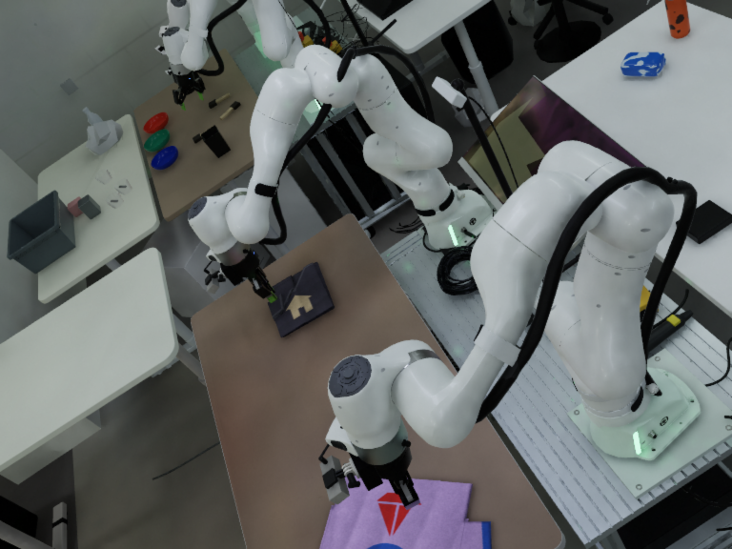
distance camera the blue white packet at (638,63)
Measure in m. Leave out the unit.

2.1

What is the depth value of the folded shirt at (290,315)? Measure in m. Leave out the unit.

2.0

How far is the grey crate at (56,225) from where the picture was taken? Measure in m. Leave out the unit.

3.0

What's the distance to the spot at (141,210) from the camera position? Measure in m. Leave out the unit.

3.1

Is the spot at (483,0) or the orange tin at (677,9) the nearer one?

orange tin at (677,9)

